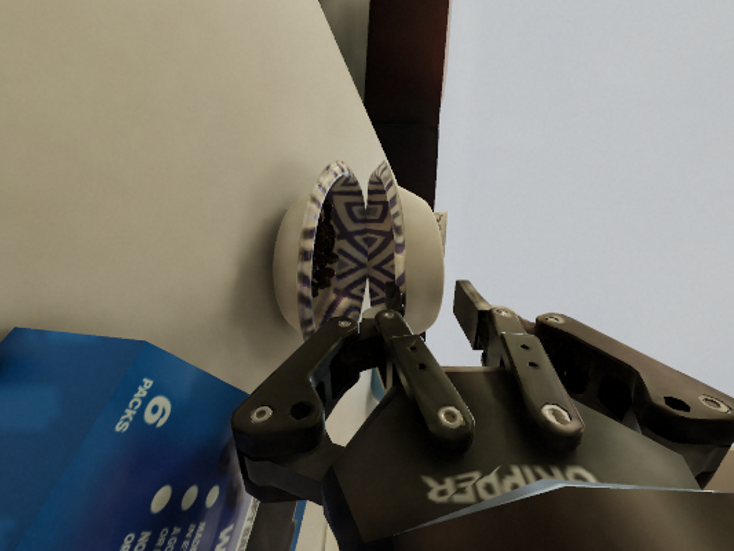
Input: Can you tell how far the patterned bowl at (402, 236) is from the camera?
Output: It's 15.4 centimetres away.
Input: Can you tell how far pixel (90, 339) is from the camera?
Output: It's 7.2 centimetres away.
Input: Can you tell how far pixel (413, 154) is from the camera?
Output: It's 124.4 centimetres away.
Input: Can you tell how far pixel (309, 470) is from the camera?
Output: It's 7.1 centimetres away.
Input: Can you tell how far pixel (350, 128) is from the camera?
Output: It's 32.2 centimetres away.
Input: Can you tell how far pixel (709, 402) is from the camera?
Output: It's 7.5 centimetres away.
